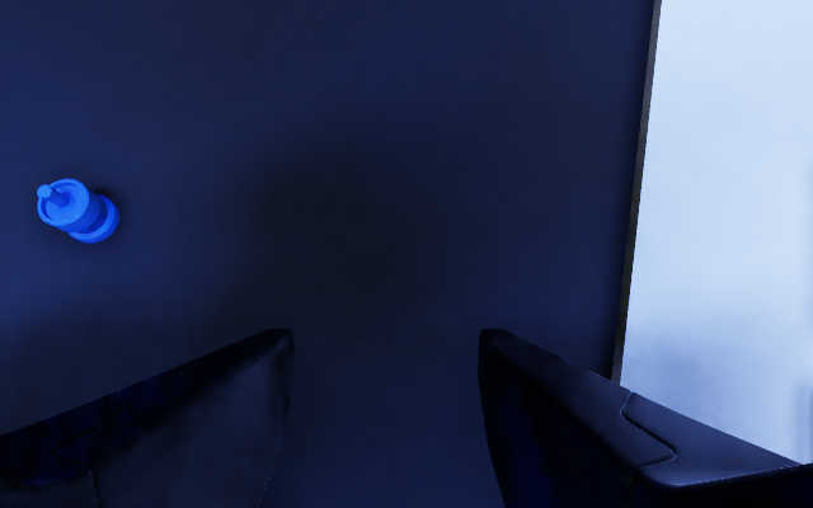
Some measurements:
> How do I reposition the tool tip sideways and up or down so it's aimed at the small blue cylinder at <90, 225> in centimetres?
Shift 8.5 cm left and 1.4 cm up.
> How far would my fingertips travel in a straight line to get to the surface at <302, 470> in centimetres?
Around 5.7 cm to the surface at <302, 470>.
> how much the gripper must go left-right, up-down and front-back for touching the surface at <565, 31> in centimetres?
You'd move 5.7 cm right, 7.1 cm up and 9.7 cm forward.
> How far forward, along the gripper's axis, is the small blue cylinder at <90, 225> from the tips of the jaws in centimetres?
Something like 5.3 cm.
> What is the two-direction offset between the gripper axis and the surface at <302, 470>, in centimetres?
The alignment correction needed for the surface at <302, 470> in the gripper's frame is 2.3 cm left and 4.5 cm down.
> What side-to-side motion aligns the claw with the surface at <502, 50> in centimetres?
Should be 3.5 cm right.
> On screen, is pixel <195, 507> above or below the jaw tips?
Pixel <195, 507> appears below the jaw tips in the image.
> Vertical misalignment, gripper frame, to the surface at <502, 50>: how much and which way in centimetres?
Roughly 6.5 cm up.
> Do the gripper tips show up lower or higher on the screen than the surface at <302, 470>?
The gripper tips are higher in the photo.
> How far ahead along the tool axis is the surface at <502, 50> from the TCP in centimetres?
Still 9.3 cm.
